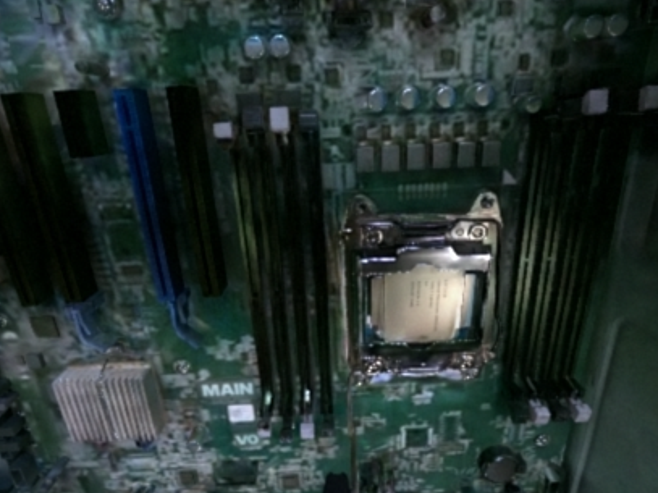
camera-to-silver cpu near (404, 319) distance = 16.3 cm
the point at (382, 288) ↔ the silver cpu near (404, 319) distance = 1.9 cm
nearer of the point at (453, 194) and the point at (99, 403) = The point at (453, 194)
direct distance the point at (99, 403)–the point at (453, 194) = 19.9 cm
